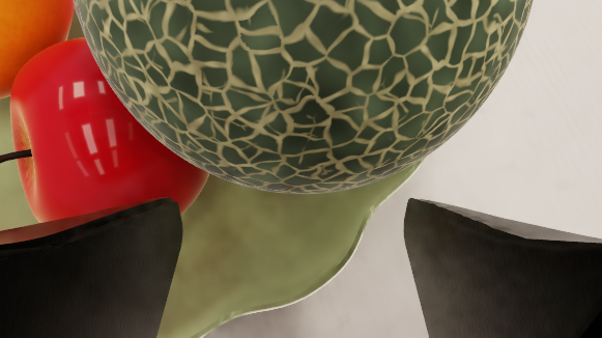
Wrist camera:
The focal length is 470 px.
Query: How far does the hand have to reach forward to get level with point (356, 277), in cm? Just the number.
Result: 3.4
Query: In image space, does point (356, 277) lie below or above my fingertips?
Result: below
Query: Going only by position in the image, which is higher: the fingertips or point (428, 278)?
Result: the fingertips
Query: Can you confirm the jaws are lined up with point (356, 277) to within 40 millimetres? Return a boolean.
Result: false
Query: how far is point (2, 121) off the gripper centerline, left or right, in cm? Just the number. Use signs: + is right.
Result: -13.2
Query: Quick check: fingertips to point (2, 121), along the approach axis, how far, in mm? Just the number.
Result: 83
